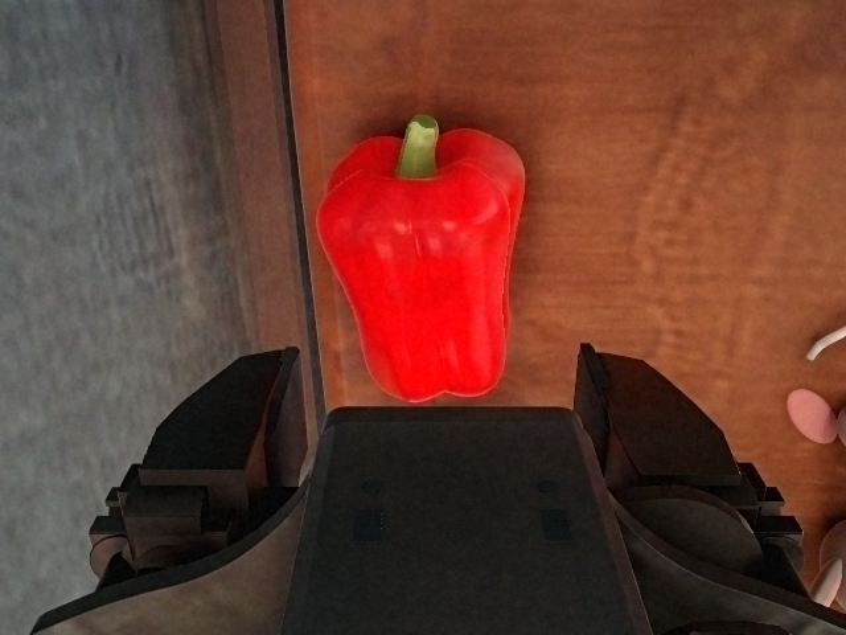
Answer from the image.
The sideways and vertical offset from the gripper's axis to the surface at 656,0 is 5.0 cm right and 6.4 cm up.
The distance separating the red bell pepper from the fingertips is 3.7 cm.
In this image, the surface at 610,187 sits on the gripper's right.
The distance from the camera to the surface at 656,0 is 18.4 cm.
